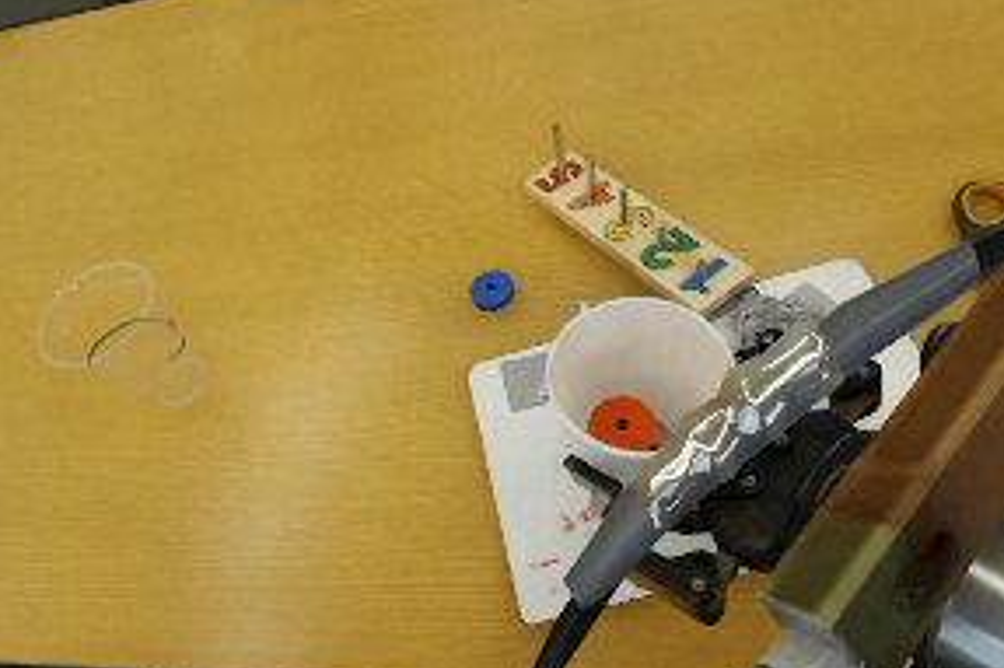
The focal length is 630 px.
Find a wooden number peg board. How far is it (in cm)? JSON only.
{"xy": [701, 278], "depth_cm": 45.9}
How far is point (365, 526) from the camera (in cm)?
45.9
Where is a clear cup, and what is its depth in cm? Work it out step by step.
Location: (131, 354)
Edges: (113, 380), (150, 275)
Apparent size = √((150 - 113)² + (380 - 275)²) = 111 px
Physical size ≈ 8.4 cm
Distance = focal length × physical size / apparent size = 630 × 8.4 / 111 = 47.7 cm
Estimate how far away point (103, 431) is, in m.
0.559
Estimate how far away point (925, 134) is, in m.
0.507
